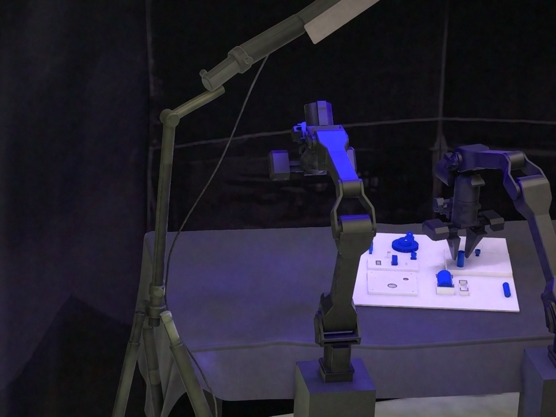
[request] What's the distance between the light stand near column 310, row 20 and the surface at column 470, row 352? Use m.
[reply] 0.83 metres
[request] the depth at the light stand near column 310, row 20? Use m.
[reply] 4.42 metres
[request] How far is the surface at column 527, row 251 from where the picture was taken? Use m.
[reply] 5.12 metres
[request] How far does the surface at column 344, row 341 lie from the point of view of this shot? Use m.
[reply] 4.48 metres
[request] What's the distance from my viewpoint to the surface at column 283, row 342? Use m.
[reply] 4.64 metres
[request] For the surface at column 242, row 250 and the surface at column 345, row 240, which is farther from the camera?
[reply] the surface at column 242, row 250
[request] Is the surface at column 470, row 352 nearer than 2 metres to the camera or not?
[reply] no
